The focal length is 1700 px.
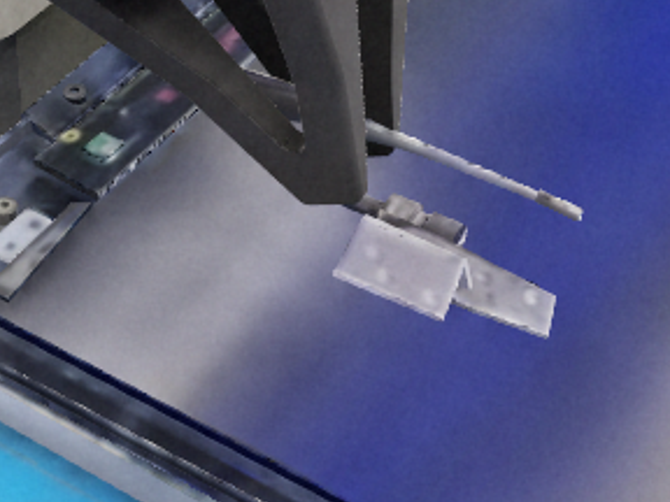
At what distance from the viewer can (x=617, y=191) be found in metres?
0.41

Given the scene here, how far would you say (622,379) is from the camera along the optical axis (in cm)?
36.5

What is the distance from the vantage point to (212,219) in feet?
1.28

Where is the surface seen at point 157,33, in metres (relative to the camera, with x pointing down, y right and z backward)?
(-0.040, -0.032, -0.312)

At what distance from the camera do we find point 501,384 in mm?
362

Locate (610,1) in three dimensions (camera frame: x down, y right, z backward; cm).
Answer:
(-6.9, 7.5, -46.1)

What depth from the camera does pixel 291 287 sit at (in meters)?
0.38

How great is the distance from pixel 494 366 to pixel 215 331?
0.198ft

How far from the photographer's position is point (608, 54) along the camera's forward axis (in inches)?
17.50

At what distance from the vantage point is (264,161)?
1.077ft

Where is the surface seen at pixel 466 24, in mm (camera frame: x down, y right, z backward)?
(-60, 35, -449)

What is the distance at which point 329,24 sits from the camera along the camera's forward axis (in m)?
0.29

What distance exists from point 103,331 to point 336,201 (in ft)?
0.22

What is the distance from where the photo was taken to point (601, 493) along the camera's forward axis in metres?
0.34

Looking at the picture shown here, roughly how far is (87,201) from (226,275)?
0.04 meters
